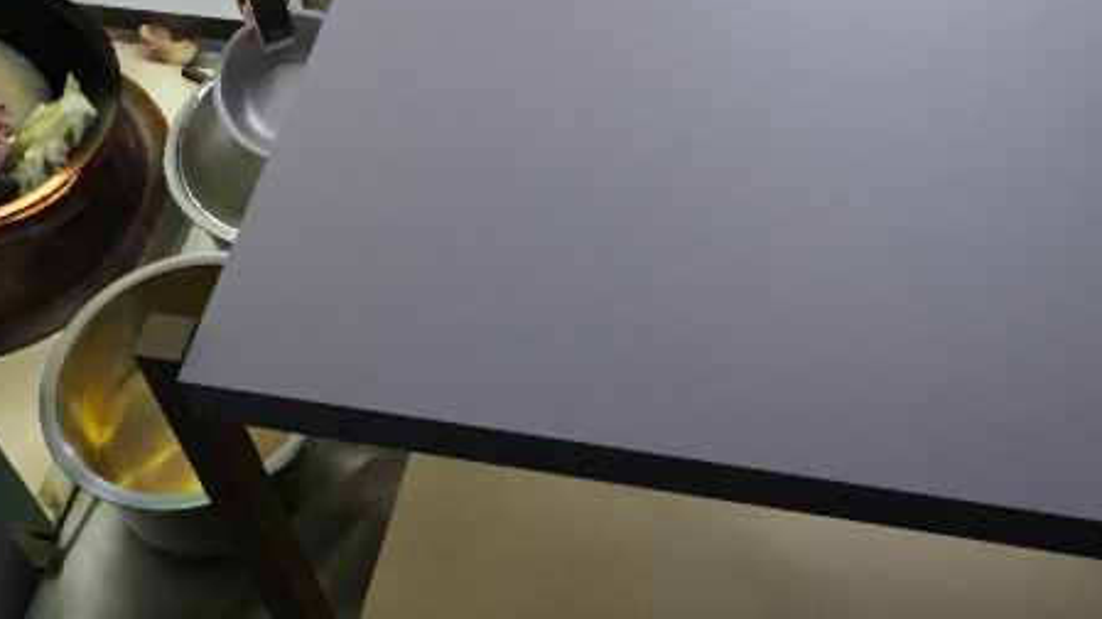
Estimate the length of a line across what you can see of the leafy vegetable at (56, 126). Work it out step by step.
True span ≈ 13.3 cm
Opposite edges: (18, 184), (80, 91)
Span in the image = √((80 - 18)² + (184 - 91)²) = 112 px
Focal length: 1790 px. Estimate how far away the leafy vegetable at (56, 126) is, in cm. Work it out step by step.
Depth = focal length · true span / span in the image = 1790 · 13.3 / 112 = 212.6 cm
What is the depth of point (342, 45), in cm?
116.1
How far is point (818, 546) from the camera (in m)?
1.40
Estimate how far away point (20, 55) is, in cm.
215.0
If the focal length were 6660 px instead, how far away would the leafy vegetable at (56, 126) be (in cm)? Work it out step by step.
Depth = focal length · true span / span in the image = 6660 · 13.3 / 112 = 790.9 cm
